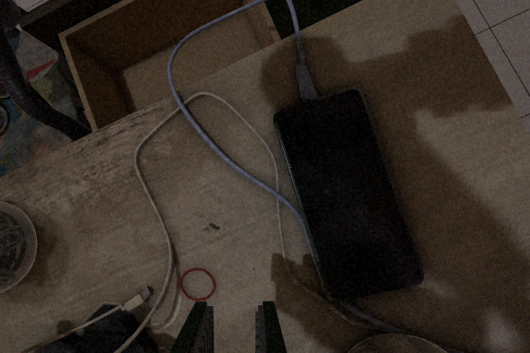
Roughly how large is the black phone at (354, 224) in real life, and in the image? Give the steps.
Physical size ≈ 16.6 cm
Endpoints: (313, 98), (377, 293)
Size in pixels = √((377 − 313)² + (293 − 98)²) = 205 px
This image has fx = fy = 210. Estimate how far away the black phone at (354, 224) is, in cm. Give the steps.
Distance = focal length × physical size / size in pixels = 210 × 16.6 / 205 = 17.0 cm
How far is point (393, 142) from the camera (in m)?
0.184
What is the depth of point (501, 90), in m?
0.176
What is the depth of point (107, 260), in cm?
20.6
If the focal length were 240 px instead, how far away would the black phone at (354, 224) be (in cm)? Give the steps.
Distance = focal length × physical size / size in pixels = 240 × 16.6 / 205 = 19.4 cm
